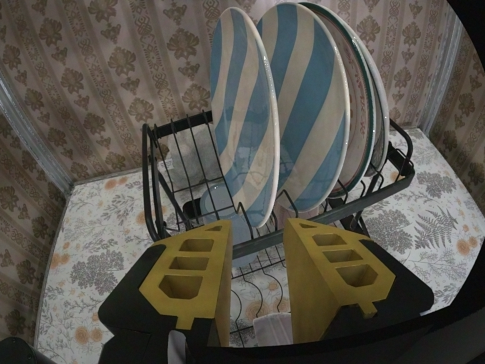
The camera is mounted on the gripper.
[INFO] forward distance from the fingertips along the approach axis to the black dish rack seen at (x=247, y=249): 5.2 cm
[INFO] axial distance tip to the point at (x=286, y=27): 15.3 cm
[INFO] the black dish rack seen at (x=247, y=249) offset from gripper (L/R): left: 0.5 cm
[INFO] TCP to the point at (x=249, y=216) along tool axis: 9.4 cm
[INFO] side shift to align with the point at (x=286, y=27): right: 3.1 cm
